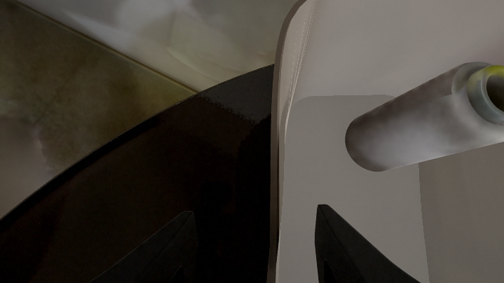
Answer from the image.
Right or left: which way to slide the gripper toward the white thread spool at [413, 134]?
Right, that's it.
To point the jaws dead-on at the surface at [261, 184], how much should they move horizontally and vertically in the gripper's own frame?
It's 0.2 cm left and 6.6 cm down in the gripper's frame.
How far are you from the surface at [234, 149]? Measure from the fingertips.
The gap is 13.3 cm.
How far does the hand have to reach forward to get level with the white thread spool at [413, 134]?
7.1 cm more.
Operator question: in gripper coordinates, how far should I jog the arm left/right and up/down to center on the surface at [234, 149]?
You'd move 2.2 cm left and 4.4 cm down.
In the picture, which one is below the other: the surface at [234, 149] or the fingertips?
In the picture, the fingertips are below the surface at [234, 149].
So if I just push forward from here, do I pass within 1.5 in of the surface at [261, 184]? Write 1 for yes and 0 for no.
0
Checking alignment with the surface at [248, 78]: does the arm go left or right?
Pretty sure it's left.
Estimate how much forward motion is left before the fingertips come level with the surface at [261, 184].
It's 11.1 cm.
